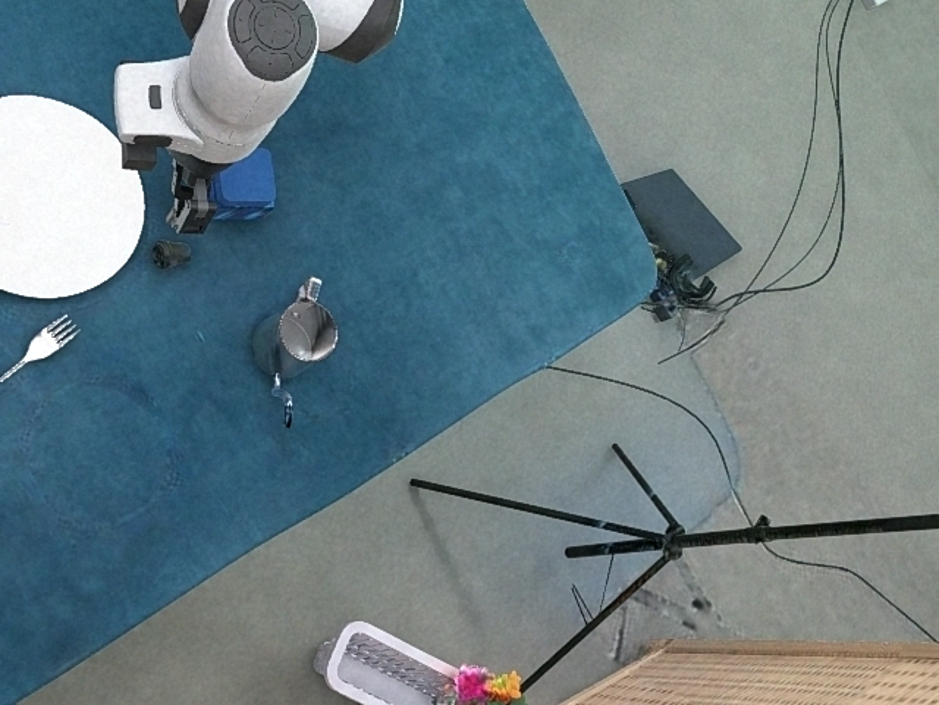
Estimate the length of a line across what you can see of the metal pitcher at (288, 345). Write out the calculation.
True span ≈ 7.4 cm
Edges: (256, 327), (316, 361)
Span in the image = sqrt((316 - 256)^2 + (361 - 327)^2) = 69 px
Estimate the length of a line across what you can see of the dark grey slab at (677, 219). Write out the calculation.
True span ≈ 25.0 cm
Edges: (650, 174), (709, 270)
Span in the image = sqrt((709 - 650)^2 + (270 - 174)^2) = 113 px
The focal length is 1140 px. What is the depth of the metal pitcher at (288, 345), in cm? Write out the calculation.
Depth = focal length * true span / span in the image = 1140 * 7.4 / 69 = 122.3 cm
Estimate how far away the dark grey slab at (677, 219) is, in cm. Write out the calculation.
Depth = focal length * true span / span in the image = 1140 * 25.0 / 113 = 252.2 cm
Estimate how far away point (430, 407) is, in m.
1.323
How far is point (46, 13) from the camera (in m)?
1.193
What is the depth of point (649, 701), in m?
1.998
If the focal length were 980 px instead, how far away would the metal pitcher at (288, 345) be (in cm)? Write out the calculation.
Depth = focal length * true span / span in the image = 980 * 7.4 / 69 = 105.1 cm
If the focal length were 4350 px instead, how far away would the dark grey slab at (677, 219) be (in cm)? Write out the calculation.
Depth = focal length * true span / span in the image = 4350 * 25.0 / 113 = 962.4 cm
